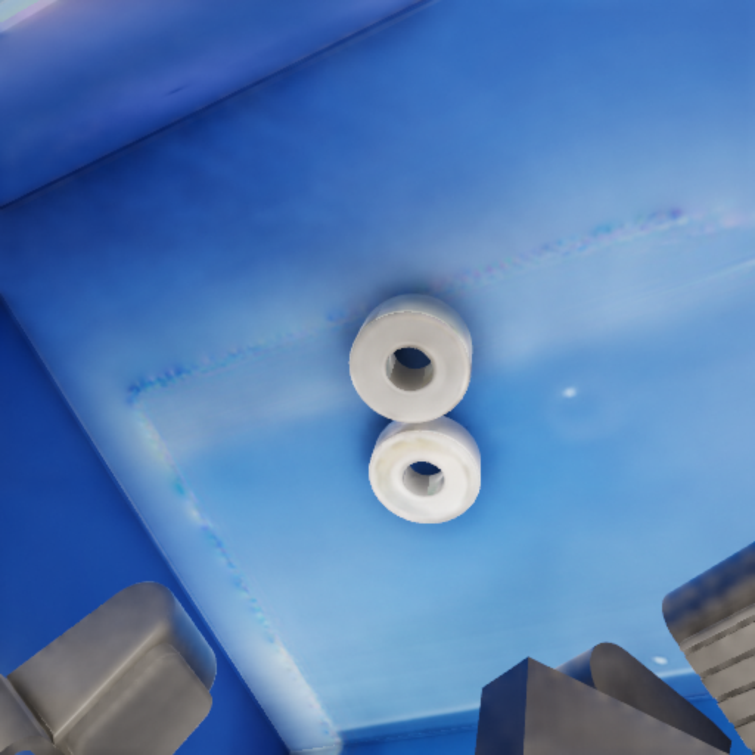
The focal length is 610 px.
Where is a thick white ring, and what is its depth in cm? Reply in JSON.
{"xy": [457, 457], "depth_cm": 19.7}
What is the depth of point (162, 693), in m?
0.093
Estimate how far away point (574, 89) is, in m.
0.163
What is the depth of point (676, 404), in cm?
19.3
